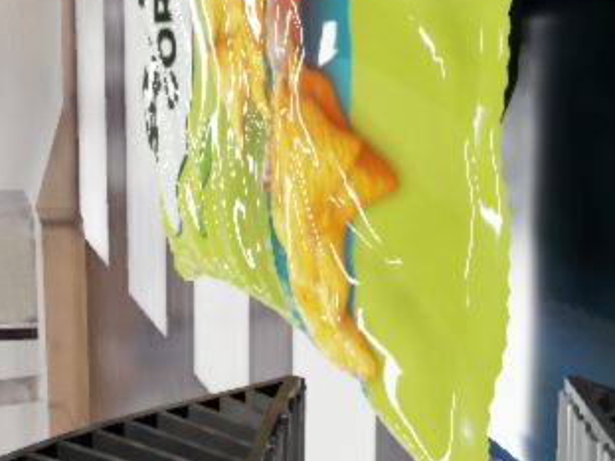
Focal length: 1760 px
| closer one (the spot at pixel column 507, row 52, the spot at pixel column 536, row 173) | spot at pixel column 507, row 52 |
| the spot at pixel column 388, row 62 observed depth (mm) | 272 |
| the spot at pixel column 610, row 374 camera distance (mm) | 290 |
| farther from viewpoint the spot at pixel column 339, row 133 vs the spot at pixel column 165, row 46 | spot at pixel column 165, row 46 |
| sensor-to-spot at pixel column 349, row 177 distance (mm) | 280 |
